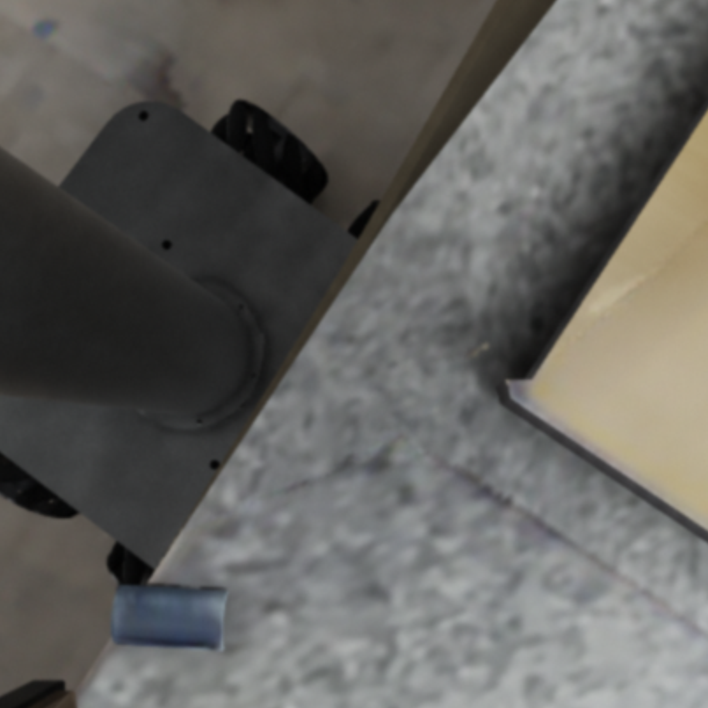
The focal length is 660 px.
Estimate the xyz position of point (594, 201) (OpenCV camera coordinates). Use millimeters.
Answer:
(54, -33, 146)

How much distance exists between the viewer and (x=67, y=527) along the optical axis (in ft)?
3.788

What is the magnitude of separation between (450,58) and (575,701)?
1.217 meters

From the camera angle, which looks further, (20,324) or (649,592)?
(20,324)

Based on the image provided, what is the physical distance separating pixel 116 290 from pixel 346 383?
1.270 ft

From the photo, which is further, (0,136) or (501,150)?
(0,136)

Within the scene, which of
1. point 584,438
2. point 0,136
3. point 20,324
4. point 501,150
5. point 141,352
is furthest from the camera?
point 0,136

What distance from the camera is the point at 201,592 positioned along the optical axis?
0.465 ft

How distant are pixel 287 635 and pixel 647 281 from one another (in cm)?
10.4

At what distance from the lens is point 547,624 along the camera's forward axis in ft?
0.441

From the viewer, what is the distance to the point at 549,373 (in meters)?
0.124

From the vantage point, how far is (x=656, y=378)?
0.121 meters

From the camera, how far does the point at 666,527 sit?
0.134 m

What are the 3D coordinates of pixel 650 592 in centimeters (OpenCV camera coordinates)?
(6.4, 5.1, 13.3)

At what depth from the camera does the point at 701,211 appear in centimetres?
12.5

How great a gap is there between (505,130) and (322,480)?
0.088m

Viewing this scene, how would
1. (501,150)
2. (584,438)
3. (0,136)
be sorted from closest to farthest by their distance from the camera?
(584,438), (501,150), (0,136)

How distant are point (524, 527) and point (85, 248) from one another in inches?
15.47

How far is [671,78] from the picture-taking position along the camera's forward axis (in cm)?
14.7

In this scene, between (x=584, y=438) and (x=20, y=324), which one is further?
(x=20, y=324)

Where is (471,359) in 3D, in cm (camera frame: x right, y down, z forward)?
(2.6, 0.1, 14.4)

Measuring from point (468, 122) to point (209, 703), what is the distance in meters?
0.140

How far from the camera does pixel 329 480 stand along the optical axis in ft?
0.472
